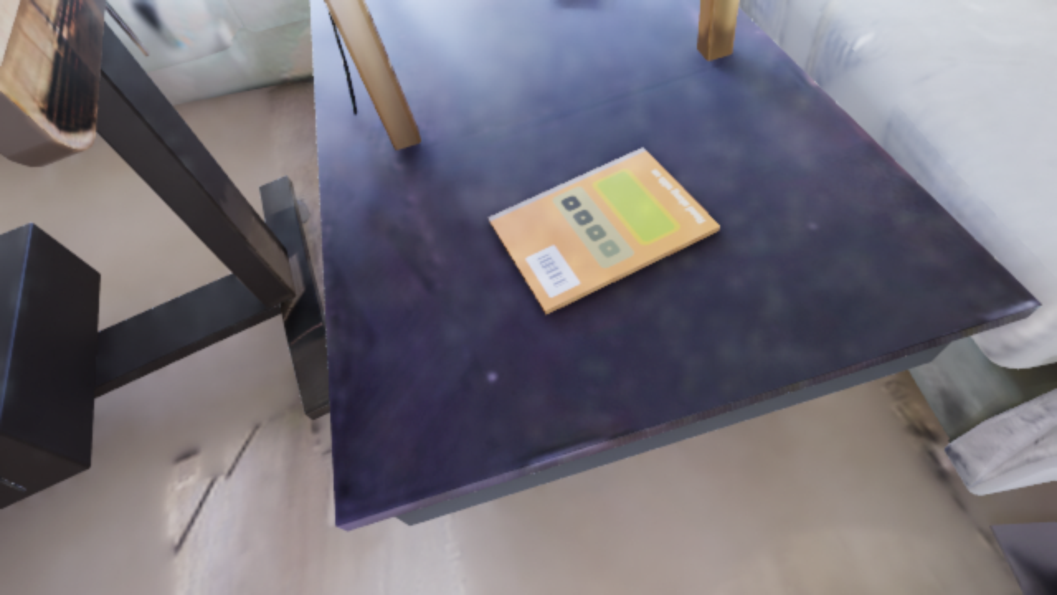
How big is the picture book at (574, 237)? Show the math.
True span ≈ 19.4 cm
Edge pixels: (516, 266), (681, 186)
Span in the image = √((681 − 516)² + (266 − 186)²) = 183 px
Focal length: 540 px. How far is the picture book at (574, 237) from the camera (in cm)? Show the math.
Distance from the camera = focal length × true span / span in the image = 540 × 19.4 / 183 = 57.2 cm
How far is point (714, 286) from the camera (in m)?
0.502
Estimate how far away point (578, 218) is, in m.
0.563
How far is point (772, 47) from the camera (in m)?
0.685
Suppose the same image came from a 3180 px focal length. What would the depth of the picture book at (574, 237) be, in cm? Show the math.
Distance from the camera = focal length × true span / span in the image = 3180 × 19.4 / 183 = 337.1 cm
